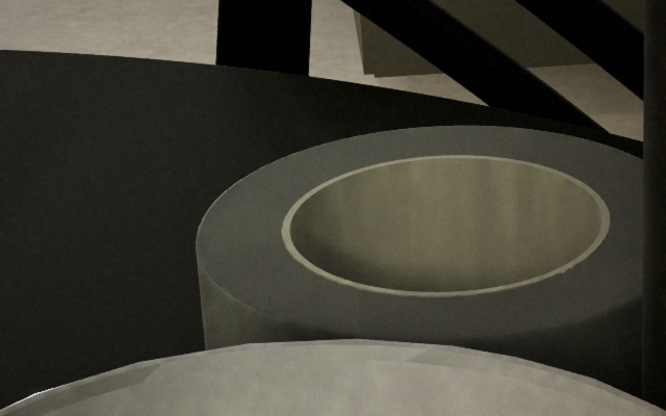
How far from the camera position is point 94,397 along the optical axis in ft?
1.357

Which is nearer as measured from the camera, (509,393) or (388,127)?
(509,393)

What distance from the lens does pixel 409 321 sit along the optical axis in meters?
0.491

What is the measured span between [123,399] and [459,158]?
0.177 metres

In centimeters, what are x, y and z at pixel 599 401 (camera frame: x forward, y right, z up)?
(40.1, 4.8, -3.5)

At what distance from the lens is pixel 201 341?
1.953 feet

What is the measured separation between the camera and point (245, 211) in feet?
1.802

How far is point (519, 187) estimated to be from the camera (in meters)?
0.568

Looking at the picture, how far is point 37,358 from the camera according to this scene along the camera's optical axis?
591mm

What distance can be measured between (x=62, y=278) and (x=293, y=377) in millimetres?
223

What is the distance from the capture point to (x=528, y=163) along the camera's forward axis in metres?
0.565

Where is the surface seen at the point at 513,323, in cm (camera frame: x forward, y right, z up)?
(48.7, 4.0, -2.5)

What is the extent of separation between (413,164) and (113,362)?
3.76 inches

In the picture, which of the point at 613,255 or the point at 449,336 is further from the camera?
the point at 613,255

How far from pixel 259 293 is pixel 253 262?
0.016 meters

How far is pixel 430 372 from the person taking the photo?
41.8cm

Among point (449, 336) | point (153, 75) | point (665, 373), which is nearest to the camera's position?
point (665, 373)

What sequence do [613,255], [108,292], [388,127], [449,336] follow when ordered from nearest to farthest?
[449,336], [613,255], [108,292], [388,127]

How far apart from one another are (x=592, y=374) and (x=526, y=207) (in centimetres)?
8.4

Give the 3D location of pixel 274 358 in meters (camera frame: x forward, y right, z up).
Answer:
(0.422, -0.011, -0.029)

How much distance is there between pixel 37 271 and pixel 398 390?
239mm

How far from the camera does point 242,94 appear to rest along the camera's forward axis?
756mm

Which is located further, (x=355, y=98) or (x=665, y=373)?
(x=355, y=98)
